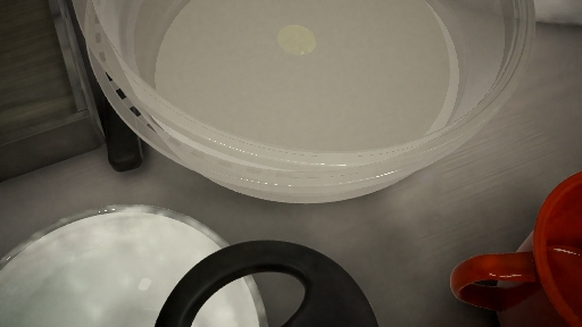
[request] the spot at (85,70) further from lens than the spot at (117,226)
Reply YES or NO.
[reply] YES.
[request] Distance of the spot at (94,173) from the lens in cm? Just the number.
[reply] 35.1
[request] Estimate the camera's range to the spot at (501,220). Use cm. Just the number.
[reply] 32.8
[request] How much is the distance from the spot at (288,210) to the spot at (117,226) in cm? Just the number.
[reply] 10.7
